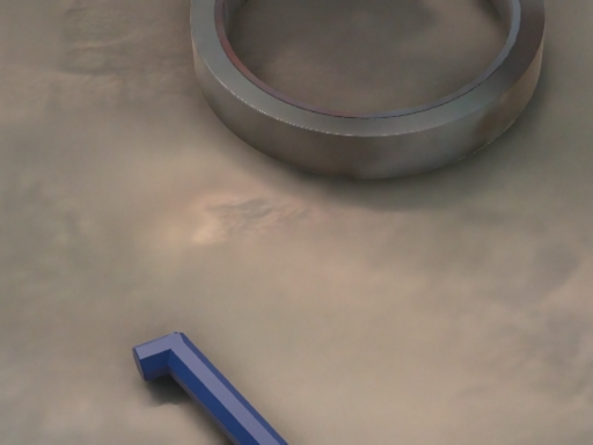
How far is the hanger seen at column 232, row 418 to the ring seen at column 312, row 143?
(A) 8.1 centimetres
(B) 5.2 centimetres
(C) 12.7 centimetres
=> A
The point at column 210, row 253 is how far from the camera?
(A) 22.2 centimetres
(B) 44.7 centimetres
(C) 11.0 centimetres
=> B
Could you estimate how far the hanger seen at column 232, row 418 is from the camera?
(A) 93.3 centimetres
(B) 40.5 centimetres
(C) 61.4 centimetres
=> B
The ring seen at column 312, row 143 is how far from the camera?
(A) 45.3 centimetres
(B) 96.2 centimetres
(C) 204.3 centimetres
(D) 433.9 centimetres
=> A
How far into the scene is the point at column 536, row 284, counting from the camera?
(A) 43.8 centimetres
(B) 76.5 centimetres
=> A
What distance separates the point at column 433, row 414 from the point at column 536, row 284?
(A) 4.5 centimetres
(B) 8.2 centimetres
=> A
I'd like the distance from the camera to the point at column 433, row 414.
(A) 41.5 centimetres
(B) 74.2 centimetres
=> A
